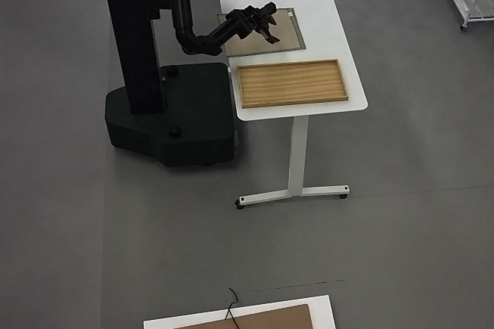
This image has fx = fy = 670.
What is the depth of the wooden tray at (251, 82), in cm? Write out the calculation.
Physical size ~ 46.9 cm
Edge pixels: (241, 86), (340, 79)
Apparent size = sqrt((340 - 241)**2 + (86 - 79)**2) = 99 px
Distance from the camera = focal length * physical size / apparent size = 670 * 46.9 / 99 = 317.4 cm
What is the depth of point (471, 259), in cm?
347.0
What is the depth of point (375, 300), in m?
3.288
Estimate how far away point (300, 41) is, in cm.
333.2
